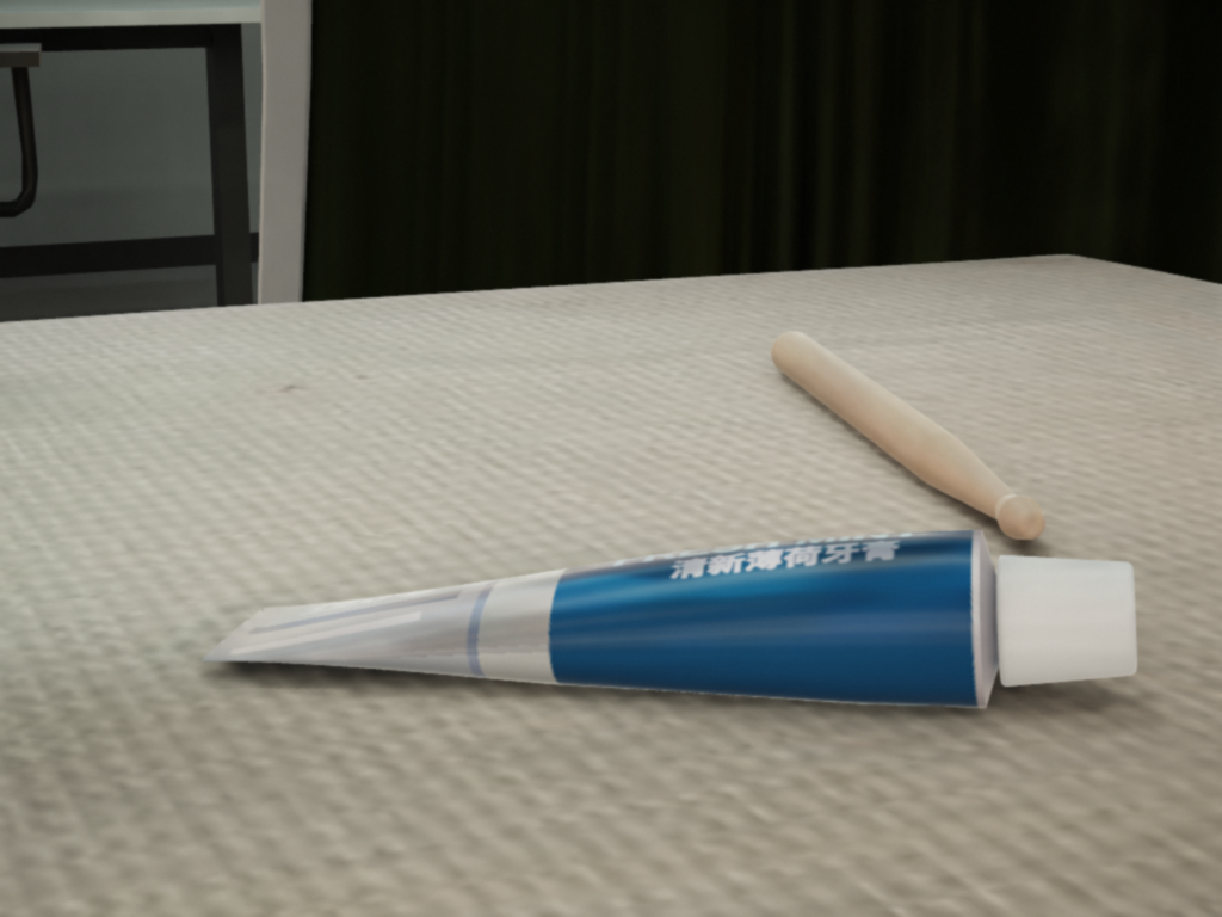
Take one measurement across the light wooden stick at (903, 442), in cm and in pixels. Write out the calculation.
Physical span ~ 1.5 cm
Endpoints: (893, 458), (923, 414)
Apparent span = sqrt((923 - 893)**2 + (458 - 414)**2) = 53 px
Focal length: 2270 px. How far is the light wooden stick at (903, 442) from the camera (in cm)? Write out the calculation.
Depth = focal length * physical span / apparent span = 2270 * 1.5 / 53 = 64.2 cm
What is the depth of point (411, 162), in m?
1.37
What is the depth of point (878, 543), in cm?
45.5
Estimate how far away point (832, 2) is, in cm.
120.9
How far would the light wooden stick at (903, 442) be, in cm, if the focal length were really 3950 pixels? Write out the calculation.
Depth = focal length * physical span / apparent span = 3950 * 1.5 / 53 = 111.8 cm
